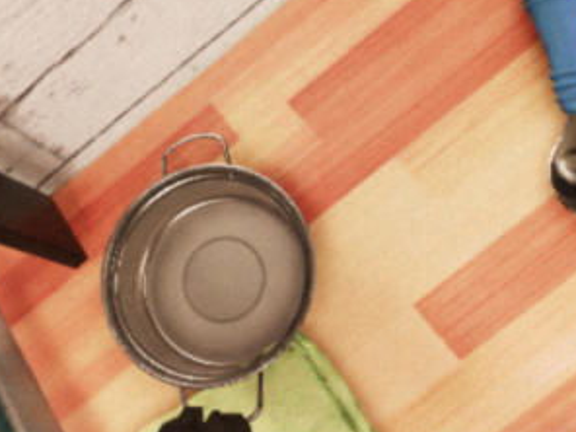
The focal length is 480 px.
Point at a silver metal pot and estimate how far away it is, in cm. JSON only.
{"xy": [236, 269], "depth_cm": 23.7}
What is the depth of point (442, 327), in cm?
21.0
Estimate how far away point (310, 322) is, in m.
0.224
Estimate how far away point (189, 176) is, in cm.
22.5
